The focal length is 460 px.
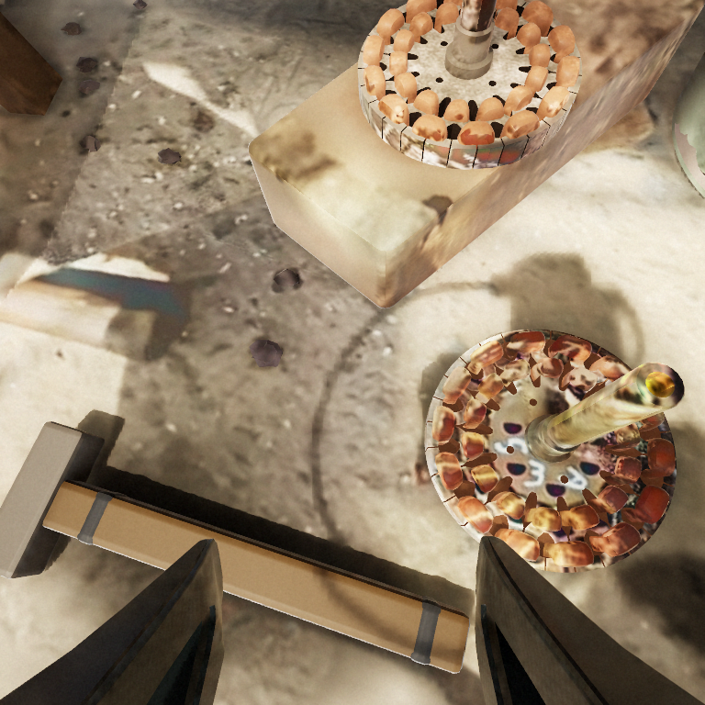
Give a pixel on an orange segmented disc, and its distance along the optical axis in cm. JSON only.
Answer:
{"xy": [447, 86], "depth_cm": 25.1}

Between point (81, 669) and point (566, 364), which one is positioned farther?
point (566, 364)

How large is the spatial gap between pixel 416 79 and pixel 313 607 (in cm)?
28.5

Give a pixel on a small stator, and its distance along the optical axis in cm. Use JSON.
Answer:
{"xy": [584, 424], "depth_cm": 19.1}

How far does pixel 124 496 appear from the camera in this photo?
0.261 metres

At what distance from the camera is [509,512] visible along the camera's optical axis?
0.771 ft

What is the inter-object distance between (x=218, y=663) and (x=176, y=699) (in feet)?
0.034

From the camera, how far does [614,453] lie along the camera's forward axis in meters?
0.259

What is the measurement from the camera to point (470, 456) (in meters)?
0.249

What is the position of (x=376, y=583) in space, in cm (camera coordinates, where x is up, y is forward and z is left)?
(-11.8, 23.3, -1.2)

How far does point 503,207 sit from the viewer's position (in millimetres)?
304

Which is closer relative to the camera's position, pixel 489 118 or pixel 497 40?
pixel 489 118

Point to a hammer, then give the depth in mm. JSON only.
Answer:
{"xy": [25, 516], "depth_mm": 243}

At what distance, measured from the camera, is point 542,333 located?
0.268m

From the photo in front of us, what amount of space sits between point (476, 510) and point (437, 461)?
31 millimetres

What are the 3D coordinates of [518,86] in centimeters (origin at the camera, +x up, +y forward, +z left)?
(14.0, 24.0, -8.7)

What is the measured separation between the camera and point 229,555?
23.5cm

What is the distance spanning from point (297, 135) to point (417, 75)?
75 millimetres

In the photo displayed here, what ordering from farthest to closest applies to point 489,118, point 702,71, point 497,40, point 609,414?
1. point 702,71
2. point 497,40
3. point 489,118
4. point 609,414

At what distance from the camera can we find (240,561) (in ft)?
0.766
